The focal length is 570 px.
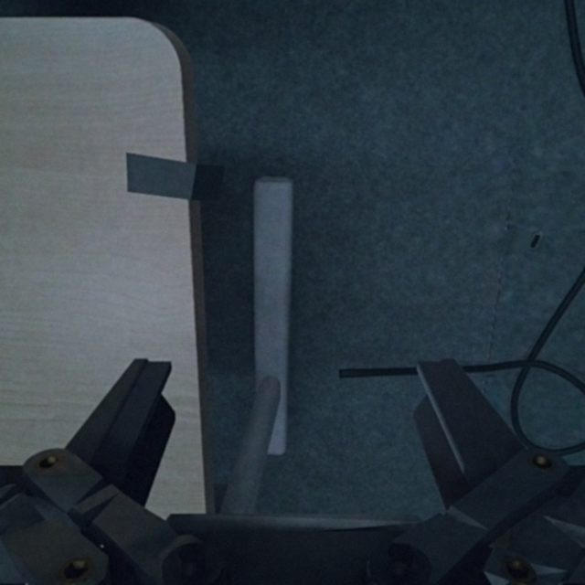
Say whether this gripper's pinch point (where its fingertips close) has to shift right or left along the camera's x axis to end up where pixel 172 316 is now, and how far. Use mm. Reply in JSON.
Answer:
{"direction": "left", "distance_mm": 77}

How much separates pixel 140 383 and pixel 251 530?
0.070 metres

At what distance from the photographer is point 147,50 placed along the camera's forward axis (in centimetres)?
30.9

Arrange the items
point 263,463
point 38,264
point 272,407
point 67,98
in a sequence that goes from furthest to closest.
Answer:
point 272,407, point 263,463, point 38,264, point 67,98

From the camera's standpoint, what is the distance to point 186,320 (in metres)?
0.363

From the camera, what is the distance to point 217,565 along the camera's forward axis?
0.316 feet

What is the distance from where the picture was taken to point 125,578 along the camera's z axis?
0.101m

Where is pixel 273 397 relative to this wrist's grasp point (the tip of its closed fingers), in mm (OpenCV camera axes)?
(-31, 141, 720)

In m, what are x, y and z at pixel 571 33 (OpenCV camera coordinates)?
(0.393, -0.365, 0.809)

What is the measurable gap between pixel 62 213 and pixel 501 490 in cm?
30.7

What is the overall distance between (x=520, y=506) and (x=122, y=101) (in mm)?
291

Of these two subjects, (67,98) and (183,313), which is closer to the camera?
(67,98)

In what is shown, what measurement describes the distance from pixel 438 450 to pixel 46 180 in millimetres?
281

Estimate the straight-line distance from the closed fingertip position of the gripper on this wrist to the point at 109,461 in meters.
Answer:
0.081

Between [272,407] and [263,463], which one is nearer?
[263,463]

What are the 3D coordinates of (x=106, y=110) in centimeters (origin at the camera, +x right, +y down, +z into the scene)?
(-10.5, -10.3, 32.3)

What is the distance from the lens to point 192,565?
3.69 inches

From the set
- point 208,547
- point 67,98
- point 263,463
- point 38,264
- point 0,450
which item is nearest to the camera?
point 208,547

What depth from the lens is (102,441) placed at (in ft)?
0.463

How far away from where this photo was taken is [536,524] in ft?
0.357

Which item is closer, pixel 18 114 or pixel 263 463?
pixel 18 114

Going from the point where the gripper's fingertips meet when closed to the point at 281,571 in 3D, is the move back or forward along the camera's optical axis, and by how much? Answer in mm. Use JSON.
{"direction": "back", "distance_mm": 99}

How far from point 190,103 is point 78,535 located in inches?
10.77

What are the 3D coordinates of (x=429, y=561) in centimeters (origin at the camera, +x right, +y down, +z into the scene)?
(2.3, 4.5, 9.7)

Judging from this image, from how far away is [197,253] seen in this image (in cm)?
36.1

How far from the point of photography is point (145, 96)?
12.51 inches

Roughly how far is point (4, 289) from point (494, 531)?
34.8 centimetres
